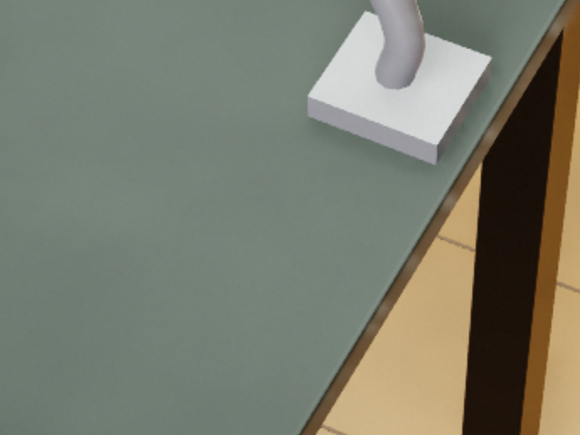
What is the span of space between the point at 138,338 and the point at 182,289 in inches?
1.05

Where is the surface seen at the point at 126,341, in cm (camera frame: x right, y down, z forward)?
(-5.9, 4.5, 90.6)

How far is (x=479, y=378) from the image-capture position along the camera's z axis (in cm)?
156.2

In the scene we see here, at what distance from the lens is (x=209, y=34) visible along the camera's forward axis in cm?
99.9

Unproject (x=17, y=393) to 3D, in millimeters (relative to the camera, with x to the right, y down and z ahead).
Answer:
(-97, 63, 893)

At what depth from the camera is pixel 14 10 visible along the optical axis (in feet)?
3.310

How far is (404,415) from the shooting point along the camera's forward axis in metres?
1.765

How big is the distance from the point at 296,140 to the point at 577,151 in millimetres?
973

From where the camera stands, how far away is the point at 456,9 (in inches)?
39.61

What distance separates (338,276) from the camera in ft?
3.030

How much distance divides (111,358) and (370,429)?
0.871 meters

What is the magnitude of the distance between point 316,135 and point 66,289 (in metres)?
0.118

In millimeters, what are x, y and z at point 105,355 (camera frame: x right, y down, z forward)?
(-67, 50, 903)

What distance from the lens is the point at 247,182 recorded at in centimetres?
95.2

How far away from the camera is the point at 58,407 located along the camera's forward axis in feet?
2.917

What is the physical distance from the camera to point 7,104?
3.208 ft
